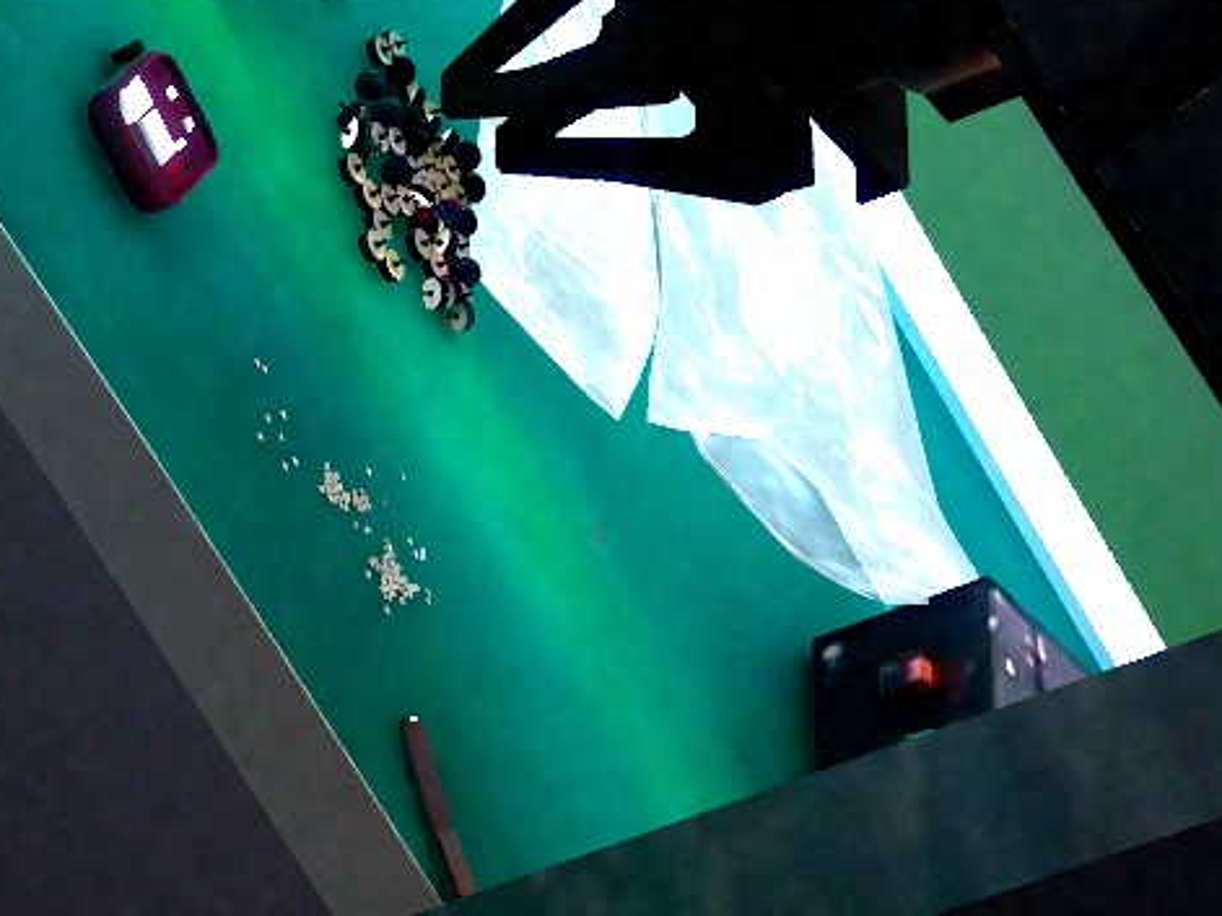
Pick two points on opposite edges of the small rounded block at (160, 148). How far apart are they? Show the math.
Real size ≈ 3.5 cm
Edge pixels: (119, 70), (186, 197)
Size in the image = √((186 − 119)² + (197 − 70)²) = 144 px
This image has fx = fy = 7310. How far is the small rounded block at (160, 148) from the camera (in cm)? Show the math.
Distance from the camera = focal length × real size ÷ size in the image = 7310 × 3.5 ÷ 144 = 177.7 cm
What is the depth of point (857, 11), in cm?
182.8
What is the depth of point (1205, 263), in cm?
174.4
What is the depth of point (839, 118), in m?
1.851
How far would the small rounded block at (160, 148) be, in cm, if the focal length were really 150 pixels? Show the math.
Distance from the camera = focal length × real size ÷ size in the image = 150 × 3.5 ÷ 144 = 3.6 cm
